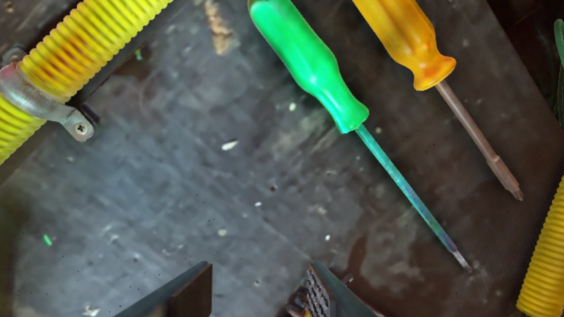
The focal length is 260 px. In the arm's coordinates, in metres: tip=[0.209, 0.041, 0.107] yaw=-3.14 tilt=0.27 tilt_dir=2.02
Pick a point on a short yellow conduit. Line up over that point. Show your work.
Short yellow conduit: pixel (553, 294)
Going straight down, the gripper lands at: (256, 249)
Offset right in the picture ≈ 0.215 m
Offset up in the picture ≈ -0.034 m
Picture right, in the arm's axes = (cos(yaw), sin(yaw)) = (cos(-3.14), sin(-3.14)) = (-1.000, -0.002)
Picture up, in the arm's axes = (-sin(yaw), cos(yaw)) = (0.002, -1.000)
Move = offset right · picture right + offset up · picture up = 0.215 · (-1.000, -0.002) + (-0.034) · (0.002, -1.000) = (-0.215, 0.034) m
Goal = tip + move = (0.209, 0.041) + (-0.215, 0.034) = (-0.006, 0.075) m
Length of the move = √((-0.215)² + 0.034²) = 0.218 m
Lined up already (within 0.02 m)? 0.218 ≥ 0.02, so no
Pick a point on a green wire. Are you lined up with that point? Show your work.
Green wire: pixel (562, 29)
Going straight down, the gripper lands at: (256, 249)
Offset right in the picture ≈ 0.232 m
Offset up in the picture ≈ 0.159 m
Picture right, in the arm's axes = (cos(yaw), sin(yaw)) = (cos(-3.14), sin(-3.14)) = (-1.000, -0.002)
Picture up, in the arm's axes = (-sin(yaw), cos(yaw)) = (0.002, -1.000)
Move = offset right · picture right + offset up · picture up = 0.232 · (-1.000, -0.002) + 0.159 · (0.002, -1.000) = (-0.232, -0.159) m
Goal = tip + move = (0.209, 0.041) + (-0.232, -0.159) = (-0.023, -0.118) m
Length of the move = √((-0.232)² + (-0.159)²) = 0.281 m
Lined up (within 0.02 m)? 0.281 ≥ 0.02, so no
